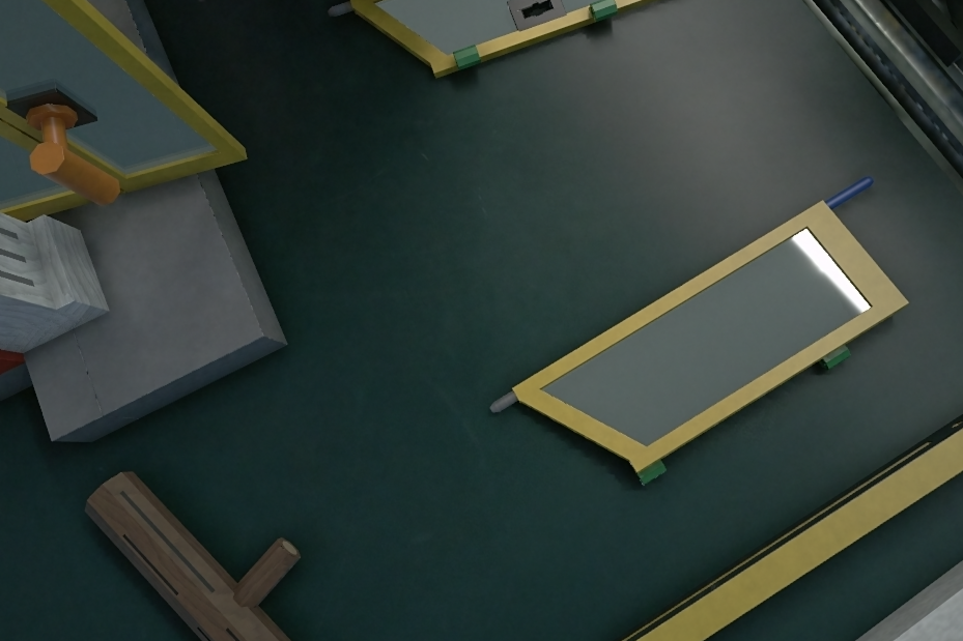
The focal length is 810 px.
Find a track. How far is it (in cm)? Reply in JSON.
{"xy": [824, 542], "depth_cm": 32.7}
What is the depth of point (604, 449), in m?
0.36
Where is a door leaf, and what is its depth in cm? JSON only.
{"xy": [783, 333], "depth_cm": 35.9}
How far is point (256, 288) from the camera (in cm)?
37.7
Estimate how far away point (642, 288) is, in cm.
37.9
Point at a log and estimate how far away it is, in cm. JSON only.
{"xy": [141, 520], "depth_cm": 34.7}
